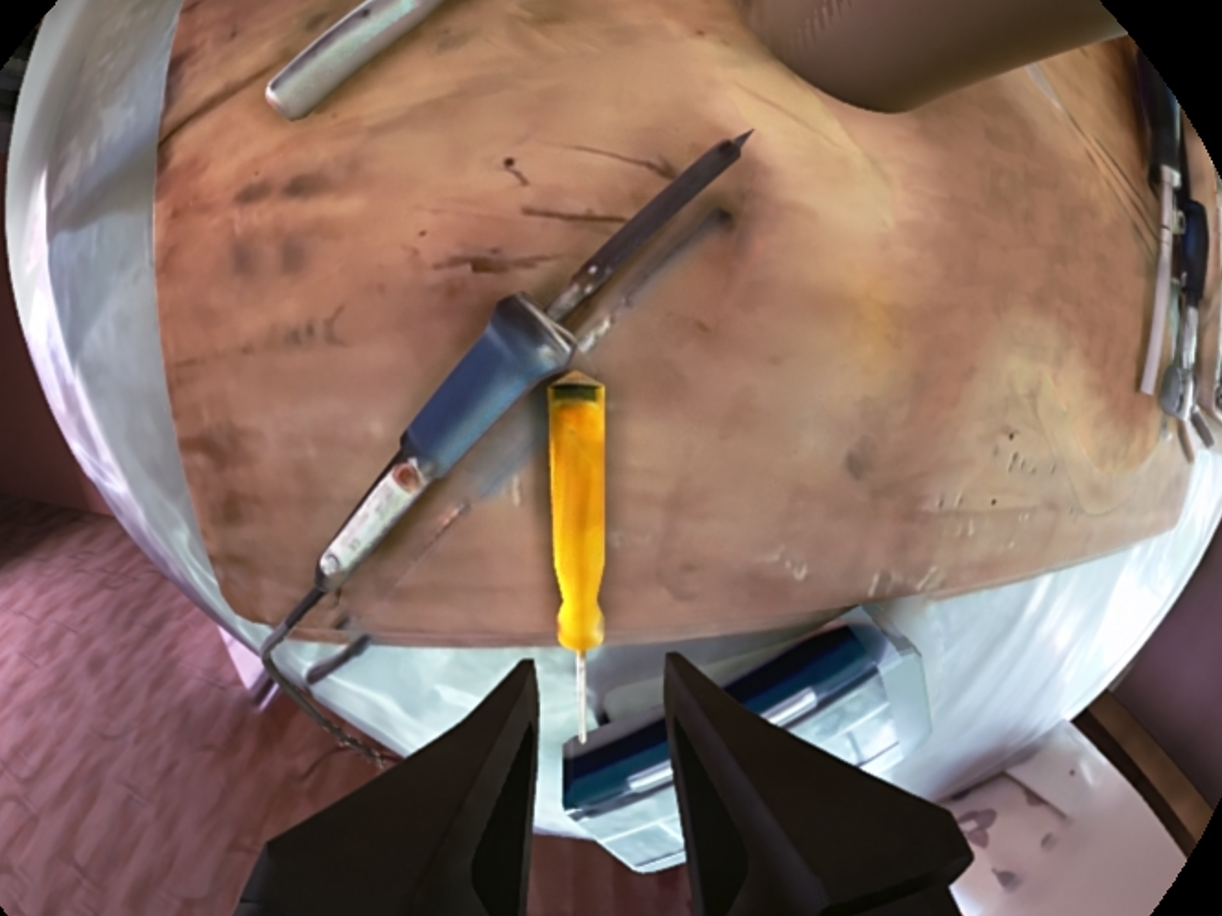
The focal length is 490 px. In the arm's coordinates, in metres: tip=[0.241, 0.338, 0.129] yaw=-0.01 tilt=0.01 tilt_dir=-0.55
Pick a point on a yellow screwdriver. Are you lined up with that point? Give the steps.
Yellow screwdriver: pixel (585, 524)
Spot straight below the gripper: (592, 550)
Gap right in the picture ≈ -0.001 m
Gap up in the picture ≈ 0.011 m
Picture right, in the arm's axes = (cos(yaw), sin(yaw)) = (cos(-0.01), sin(-0.01)) = (1.000, -0.010)
Picture up, in the arm's axes = (-sin(yaw), cos(yaw)) = (0.010, 1.000)
Move = gap right × picture right + gap up × picture up = -0.001 × (1.000, -0.010) + 0.011 × (0.010, 1.000) = (-0.001, 0.011) m
Goal = tip + move = (0.241, 0.338) + (-0.001, 0.011) = (0.240, 0.349) m
Distance to move = √((-0.001)² + 0.011²) = 0.011 m
Lined up (within 0.02 m)? 0.011 < 0.02, so yes
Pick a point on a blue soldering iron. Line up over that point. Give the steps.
Blue soldering iron: pixel (500, 375)
Spot straight below the gripper: (592, 550)
Gap right in the picture ≈ -0.024 m
Gap up in the picture ≈ 0.062 m
Picture right, in the arm's axes = (cos(yaw), sin(yaw)) = (cos(-0.01), sin(-0.01)) = (1.000, -0.010)
Picture up, in the arm's axes = (-sin(yaw), cos(yaw)) = (0.010, 1.000)
Move = gap right × picture right + gap up × picture up = -0.024 × (1.000, -0.010) + 0.062 × (0.010, 1.000) = (-0.023, 0.062) m
Goal = tip + move = (0.241, 0.338) + (-0.023, 0.062) = (0.218, 0.400) m
Distance to move = √((-0.023)² + 0.062²) = 0.066 m
Lined up to begin with (within 0.02 m)? 0.066 ≥ 0.02, so no
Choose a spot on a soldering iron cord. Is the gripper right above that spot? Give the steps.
Soldering iron cord: pixel (293, 693)
Spot straight below the gripper: (592, 550)
Gap right in the picture ≈ -0.165 m
Gap up in the picture ≈ -0.098 m
Picture right, in the arm's axes = (cos(yaw), sin(yaw)) = (cos(-0.01), sin(-0.01)) = (1.000, -0.010)
Picture up, in the arm's axes = (-sin(yaw), cos(yaw)) = (0.010, 1.000)
Move = gap right × picture right + gap up × picture up = -0.165 × (1.000, -0.010) + (-0.098) × (0.010, 1.000) = (-0.166, -0.096) m
Goal = tip + move = (0.241, 0.338) + (-0.166, -0.096) = (0.075, 0.242) m
Distance to move = √((-0.166)² + (-0.096)²) = 0.192 m
Lined up (within 0.02 m)? 0.192 ≥ 0.02, so no
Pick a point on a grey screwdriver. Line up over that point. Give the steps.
Grey screwdriver: pixel (340, 56)
Spot straight below the gripper: (592, 550)
Gap right in the picture ≈ -0.074 m
Gap up in the picture ≈ 0.179 m
Picture right, in the arm's axes = (cos(yaw), sin(yaw)) = (cos(-0.01), sin(-0.01)) = (1.000, -0.010)
Picture up, in the arm's axes = (-sin(yaw), cos(yaw)) = (0.010, 1.000)
Move = gap right × picture right + gap up × picture up = -0.074 × (1.000, -0.010) + 0.179 × (0.010, 1.000) = (-0.072, 0.180) m
Goal = tip + move = (0.241, 0.338) + (-0.072, 0.180) = (0.169, 0.518) m
Distance to move = √((-0.072)² + 0.180²) = 0.194 m
Lined up to begin with (within 0.02 m)? 0.194 ≥ 0.02, so no
